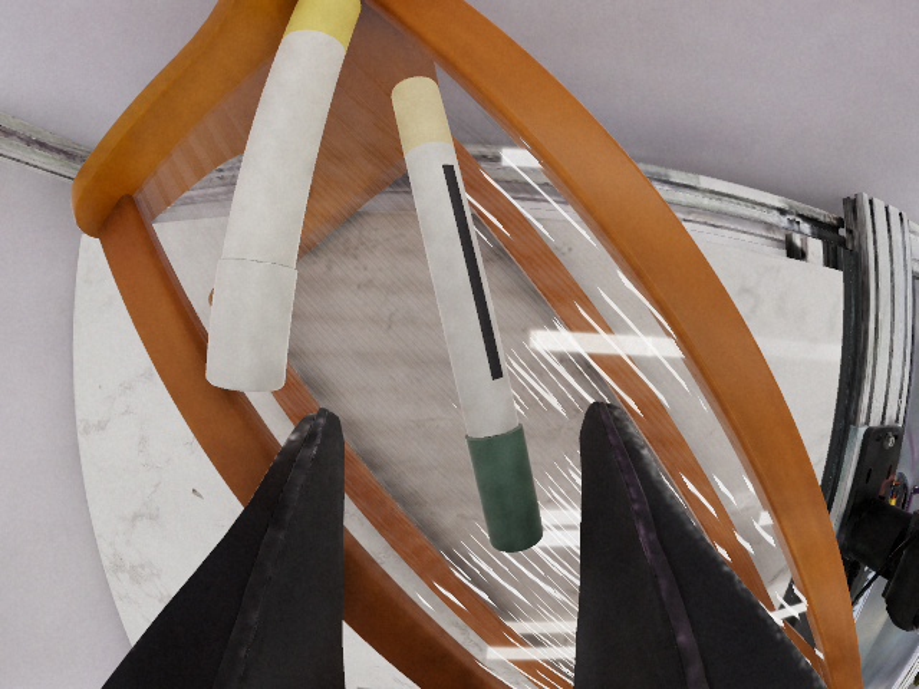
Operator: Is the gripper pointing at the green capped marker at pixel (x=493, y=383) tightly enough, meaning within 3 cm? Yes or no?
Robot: Yes
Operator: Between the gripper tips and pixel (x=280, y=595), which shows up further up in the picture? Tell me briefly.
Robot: The gripper tips are further up in the picture.
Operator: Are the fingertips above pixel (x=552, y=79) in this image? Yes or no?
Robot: No.
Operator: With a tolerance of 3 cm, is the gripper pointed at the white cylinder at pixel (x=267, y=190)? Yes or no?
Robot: No
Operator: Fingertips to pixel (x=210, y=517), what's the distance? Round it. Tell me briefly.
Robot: Around 30 cm, I'd say.
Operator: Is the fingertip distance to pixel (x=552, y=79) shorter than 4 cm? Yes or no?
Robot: No
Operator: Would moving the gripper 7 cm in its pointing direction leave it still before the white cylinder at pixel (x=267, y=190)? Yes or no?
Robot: No
